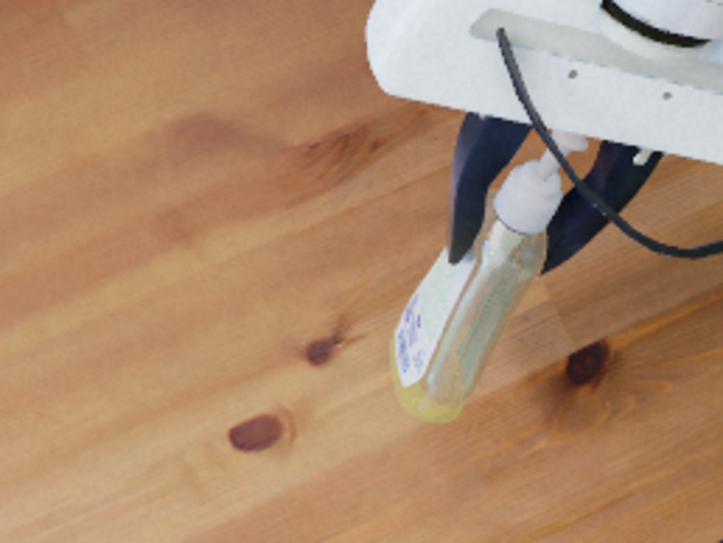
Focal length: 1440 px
What depth would a depth sensor at the camera report for the clear pump bottle at pixel <472, 314>?
A) 688 mm B) 335 mm
=> A
I need to know: is the surface at <631, 320> nearer the camera than the surface at <466, 163> is?
A) Yes B) No
=> B
How far away from the viewer does the surface at <18, 407> sit?
A) 3853 mm B) 1838 mm C) 418 mm D) 877 mm
=> D
the depth at the surface at <323, 65>?
A) 921 mm B) 514 mm C) 287 mm D) 1648 mm
=> A
